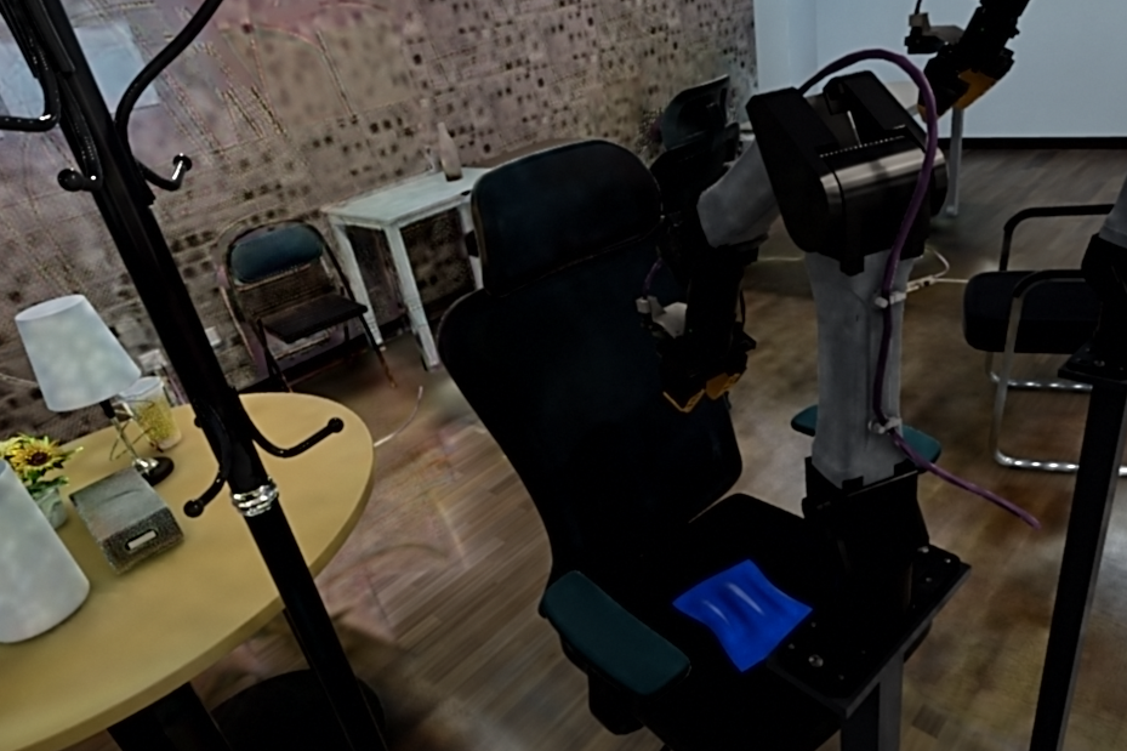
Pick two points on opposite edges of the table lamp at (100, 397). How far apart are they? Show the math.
True span ≈ 40.3 cm
Opposite edges: (32, 307), (162, 480)
Span in pixels = √((162 − 32)² + (480 − 307)²) = 216 px
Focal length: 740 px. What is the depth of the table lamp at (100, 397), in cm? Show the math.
Depth = focal length × true span ÷ span in pixels = 740 × 40.3 ÷ 216 = 138.1 cm
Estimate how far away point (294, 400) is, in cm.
176.3
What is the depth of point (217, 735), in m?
1.361
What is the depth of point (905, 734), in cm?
159.9
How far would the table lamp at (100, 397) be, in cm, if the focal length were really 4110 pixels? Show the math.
Depth = focal length × true span ÷ span in pixels = 4110 × 40.3 ÷ 216 = 766.8 cm
